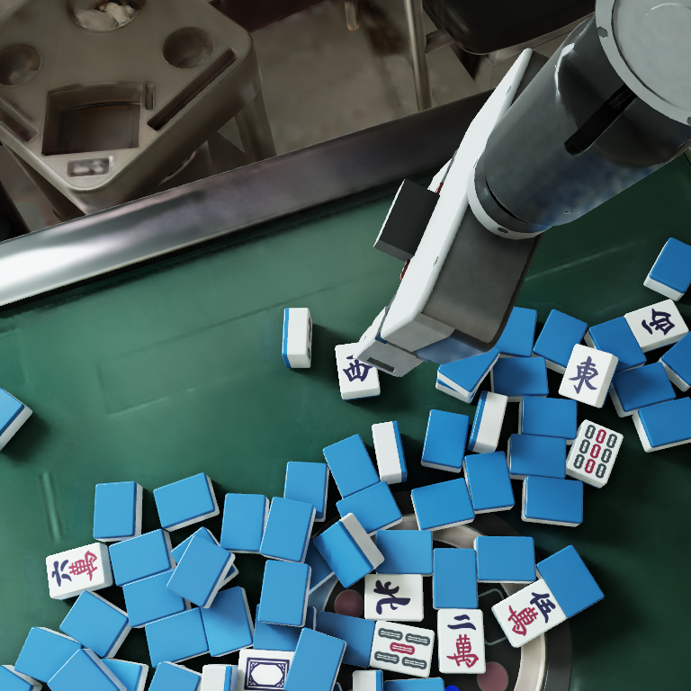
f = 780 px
Less than 100 cm between the lens and the spot at (103, 305)? Reply YES or NO.
YES

Say the depth of the loose tile at (440, 443). Report lengths in cm.
64.9 cm, roughly.

Distance of the spot at (159, 210) from the lens in cm?
76.4 cm, roughly.

Under 30 cm from the camera, the spot at (559, 99)? Reply YES or NO.
YES

Answer this for the image: the spot at (294, 681) closer to the camera than the spot at (76, 31)? Reply YES or NO.
YES

